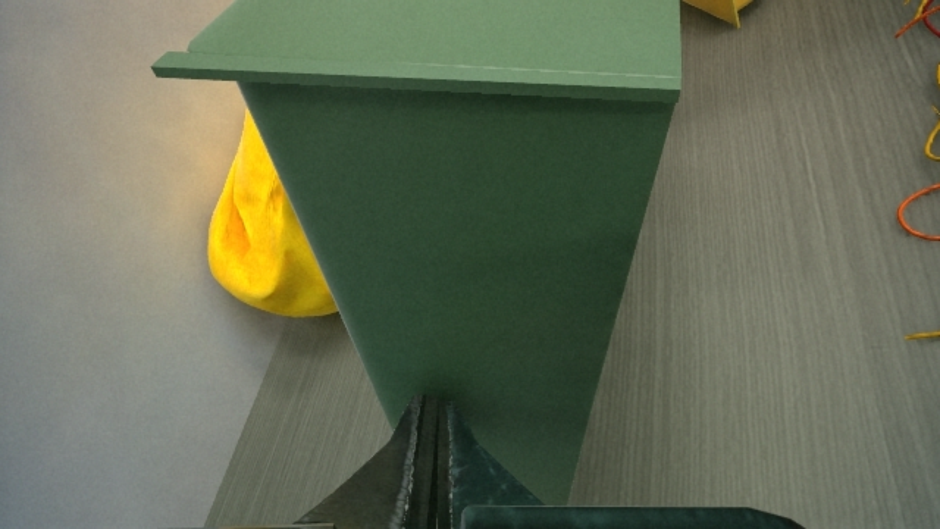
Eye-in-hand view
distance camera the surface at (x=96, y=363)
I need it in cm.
About 32.4 cm.
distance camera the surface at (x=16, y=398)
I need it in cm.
About 29.0 cm.
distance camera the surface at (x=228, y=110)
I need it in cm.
About 42.2 cm.
